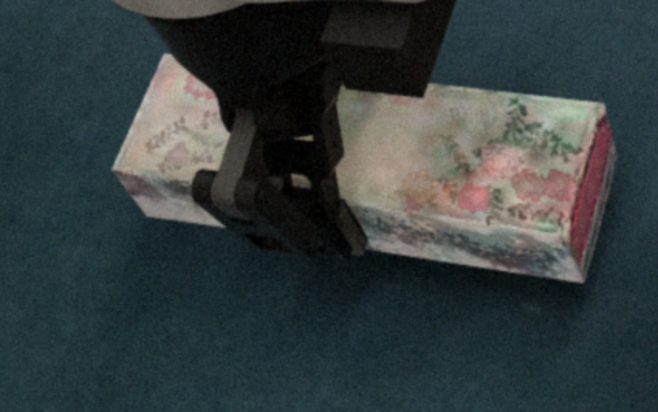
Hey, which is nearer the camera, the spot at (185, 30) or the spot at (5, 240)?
The spot at (185, 30)

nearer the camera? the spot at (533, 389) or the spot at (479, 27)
The spot at (533, 389)

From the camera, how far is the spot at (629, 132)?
58.3 cm

